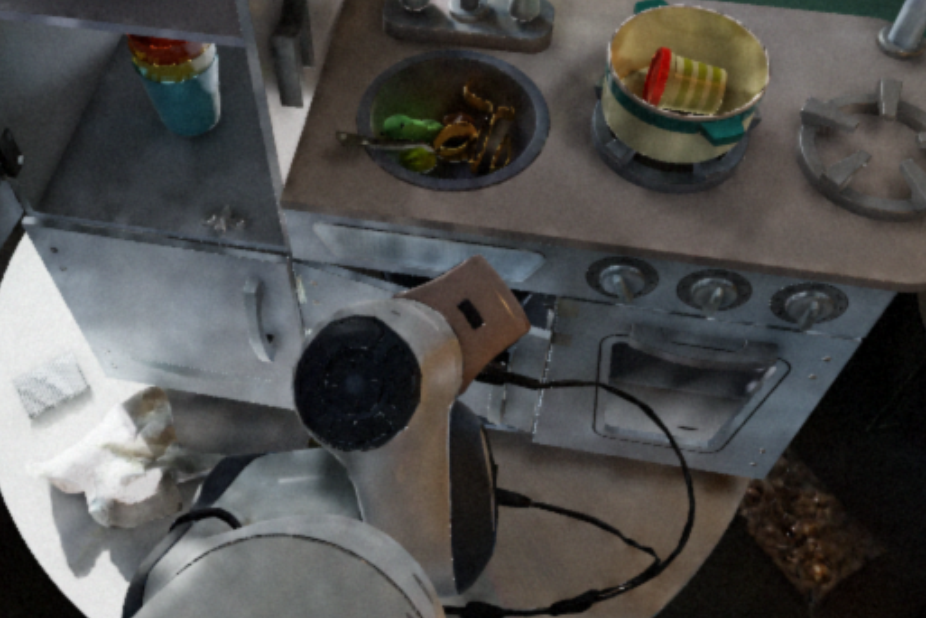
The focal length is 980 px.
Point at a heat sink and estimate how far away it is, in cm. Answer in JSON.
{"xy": [38, 382], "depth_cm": 120.6}
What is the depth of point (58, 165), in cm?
93.7
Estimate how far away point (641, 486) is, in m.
1.134
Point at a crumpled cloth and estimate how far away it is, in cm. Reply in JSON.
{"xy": [138, 459], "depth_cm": 110.3}
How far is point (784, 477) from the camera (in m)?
1.890
